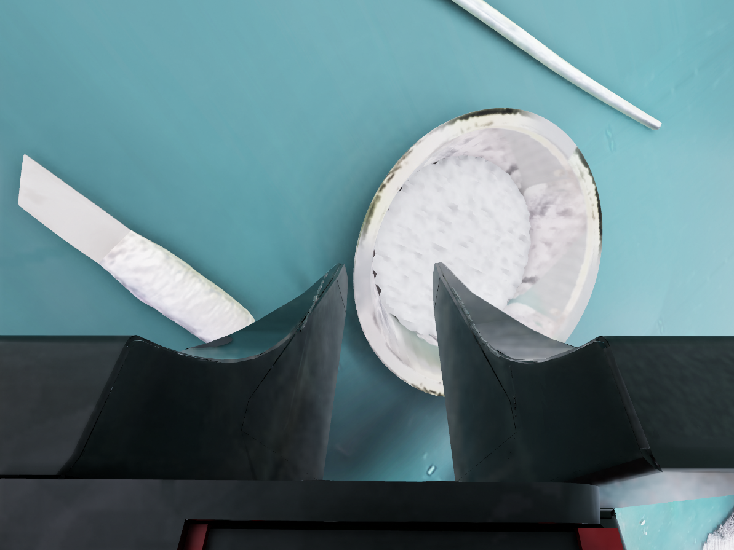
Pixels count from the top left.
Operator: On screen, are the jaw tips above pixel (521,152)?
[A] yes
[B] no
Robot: [B]
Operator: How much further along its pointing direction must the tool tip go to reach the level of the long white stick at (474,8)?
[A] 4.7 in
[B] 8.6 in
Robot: [A]
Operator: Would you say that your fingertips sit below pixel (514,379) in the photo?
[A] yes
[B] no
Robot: [B]
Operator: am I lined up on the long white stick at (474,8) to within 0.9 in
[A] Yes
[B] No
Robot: [B]
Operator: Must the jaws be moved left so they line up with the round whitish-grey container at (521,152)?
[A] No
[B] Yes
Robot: [A]
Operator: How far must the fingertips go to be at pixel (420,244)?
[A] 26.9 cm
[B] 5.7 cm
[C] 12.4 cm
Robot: [B]
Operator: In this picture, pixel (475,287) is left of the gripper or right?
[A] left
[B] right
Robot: [B]
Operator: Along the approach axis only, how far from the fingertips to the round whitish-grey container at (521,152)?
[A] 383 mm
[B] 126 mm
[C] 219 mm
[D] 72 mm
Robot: [D]
